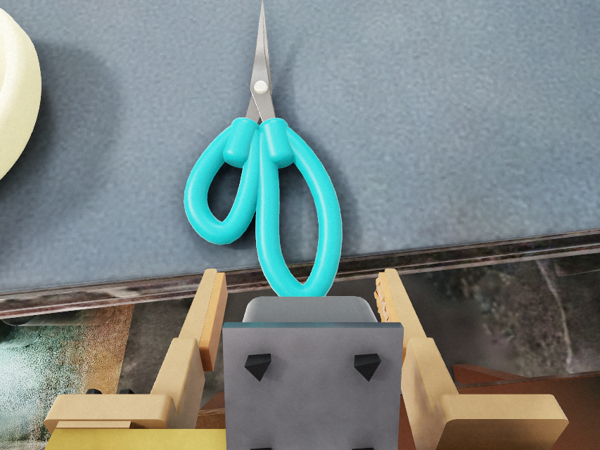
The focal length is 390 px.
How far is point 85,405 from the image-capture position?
89 mm

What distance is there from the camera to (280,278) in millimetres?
184

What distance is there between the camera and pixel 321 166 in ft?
0.648

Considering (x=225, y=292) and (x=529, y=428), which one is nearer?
(x=529, y=428)

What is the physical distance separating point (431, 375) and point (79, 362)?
964 millimetres

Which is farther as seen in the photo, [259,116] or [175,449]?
[259,116]

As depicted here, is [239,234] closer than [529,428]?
No

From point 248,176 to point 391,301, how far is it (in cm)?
9.5

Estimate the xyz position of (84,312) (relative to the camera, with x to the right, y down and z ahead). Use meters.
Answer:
(-0.426, 0.173, 0.773)

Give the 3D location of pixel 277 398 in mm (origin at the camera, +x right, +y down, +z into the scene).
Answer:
(-3, 27, 61)

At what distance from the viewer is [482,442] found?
94 millimetres

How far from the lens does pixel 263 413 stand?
61mm

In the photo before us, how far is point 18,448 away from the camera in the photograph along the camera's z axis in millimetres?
827

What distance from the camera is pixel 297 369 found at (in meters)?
0.060

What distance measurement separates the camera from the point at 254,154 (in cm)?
19.6

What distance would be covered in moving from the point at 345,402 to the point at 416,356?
0.057m

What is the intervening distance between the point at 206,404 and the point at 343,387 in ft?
2.602
